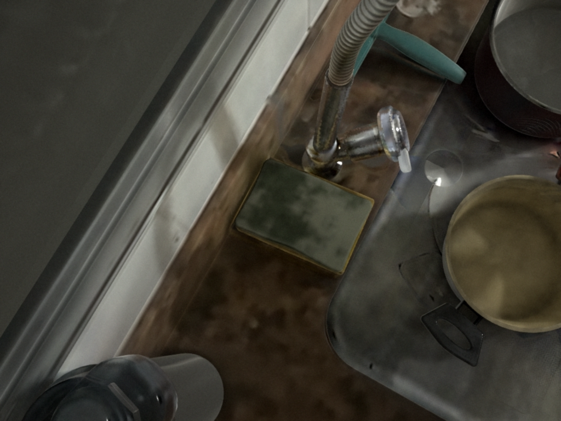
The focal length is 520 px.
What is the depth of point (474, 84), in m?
0.67
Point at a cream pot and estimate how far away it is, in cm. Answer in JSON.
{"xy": [499, 239], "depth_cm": 62.3}
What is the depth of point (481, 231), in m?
0.63
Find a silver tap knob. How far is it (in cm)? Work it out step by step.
Location: (400, 141)
Edge pixels: (386, 106), (403, 172)
Span in pixels = √((403 − 386)² + (172 − 106)²) = 68 px
Real span ≈ 6.0 cm
Distance from the camera = focal length × real span ÷ span in pixels = 520 × 6.0 ÷ 68 = 45.9 cm
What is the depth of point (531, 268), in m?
0.61
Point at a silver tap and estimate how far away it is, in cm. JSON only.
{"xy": [368, 143], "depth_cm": 46.1}
